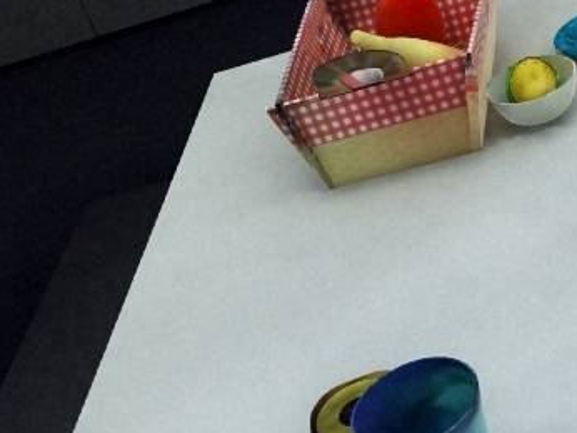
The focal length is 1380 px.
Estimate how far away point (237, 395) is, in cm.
98.8
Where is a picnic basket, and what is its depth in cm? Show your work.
Pixel: (456, 114)
Opposite edges: (293, 47), (491, 72)
Span in pixels = √((491 - 293)² + (72 - 47)²) = 200 px
True span ≈ 18.3 cm
Distance from the camera = focal length · true span / span in pixels = 1380 · 18.3 / 200 = 126.3 cm
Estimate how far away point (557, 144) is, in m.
1.156
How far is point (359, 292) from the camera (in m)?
1.055
